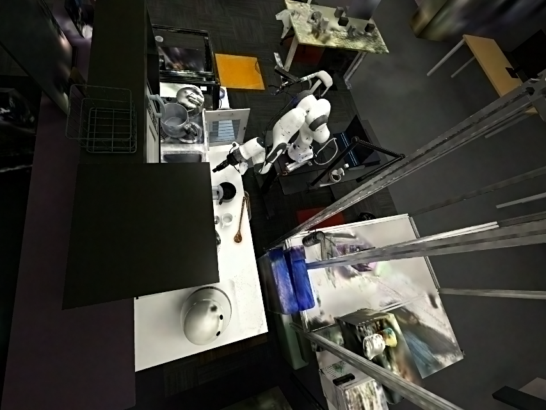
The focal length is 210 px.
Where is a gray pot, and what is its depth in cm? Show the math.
Location: (182, 127)
Opposite edges: (162, 128), (188, 116)
Apparent span = √((188 - 162)² + (128 - 116)²) = 29 px
Real span ≈ 12.4 cm
Depth = focal length × real span / apparent span = 210 × 12.4 / 29 = 89.8 cm
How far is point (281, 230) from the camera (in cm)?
243.8
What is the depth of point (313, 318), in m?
1.493
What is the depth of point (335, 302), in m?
1.568
